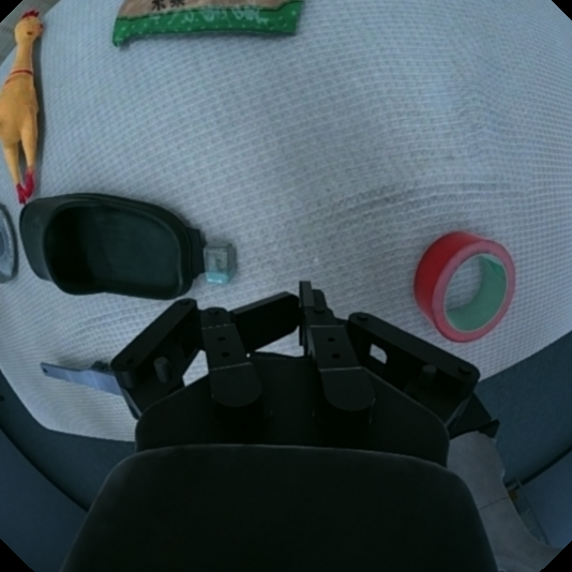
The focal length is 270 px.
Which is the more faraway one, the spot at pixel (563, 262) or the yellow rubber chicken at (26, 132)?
The more distant is the spot at pixel (563, 262).

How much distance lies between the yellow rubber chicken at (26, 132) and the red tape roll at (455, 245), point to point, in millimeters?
Best guess: 498 mm.

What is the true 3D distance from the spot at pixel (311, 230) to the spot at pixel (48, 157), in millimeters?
Straight line: 349 mm.

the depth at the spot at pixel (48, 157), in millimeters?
Roughly 216 mm.

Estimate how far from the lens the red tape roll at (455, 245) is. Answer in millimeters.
I'd say 202 mm.

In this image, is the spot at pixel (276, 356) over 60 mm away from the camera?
yes

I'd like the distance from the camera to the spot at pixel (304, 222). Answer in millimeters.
Looks like 237 mm.

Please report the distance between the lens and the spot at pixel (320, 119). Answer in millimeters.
The spot at pixel (320, 119) sits about 203 mm away.

